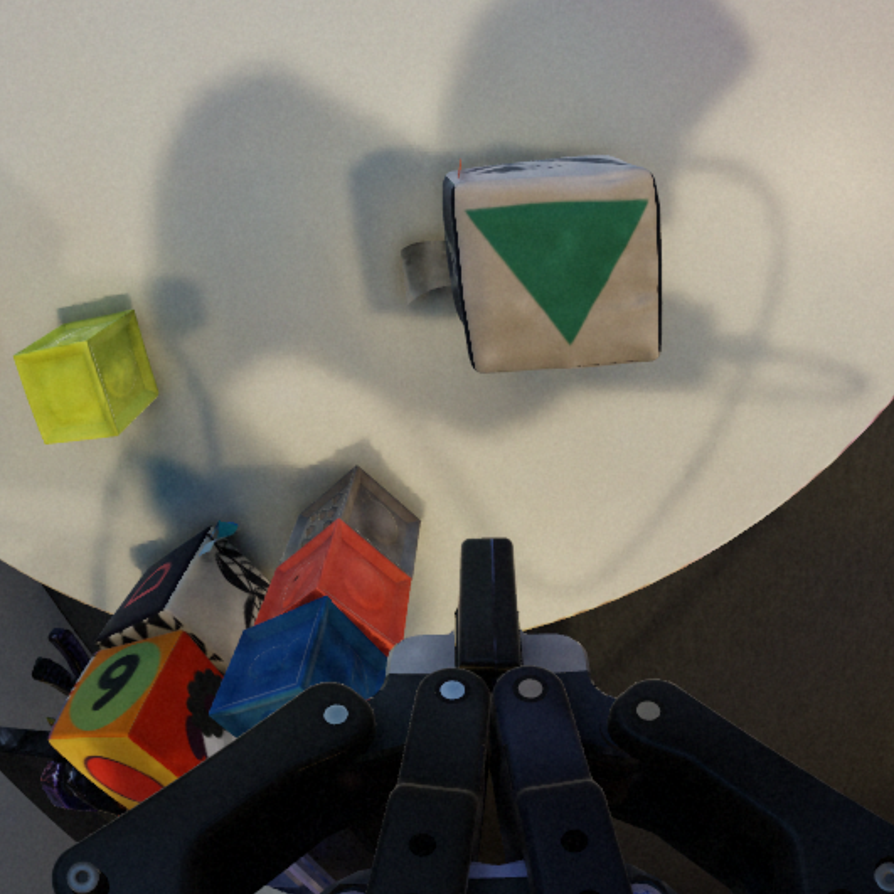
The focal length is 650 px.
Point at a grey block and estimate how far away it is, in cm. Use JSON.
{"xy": [394, 537], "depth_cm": 35.2}
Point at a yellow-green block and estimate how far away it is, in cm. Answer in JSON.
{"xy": [79, 362], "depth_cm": 29.0}
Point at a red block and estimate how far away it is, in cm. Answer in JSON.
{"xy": [329, 558], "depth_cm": 28.9}
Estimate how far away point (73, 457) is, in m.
0.37
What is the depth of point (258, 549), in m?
0.40
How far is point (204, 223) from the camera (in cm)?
30.9
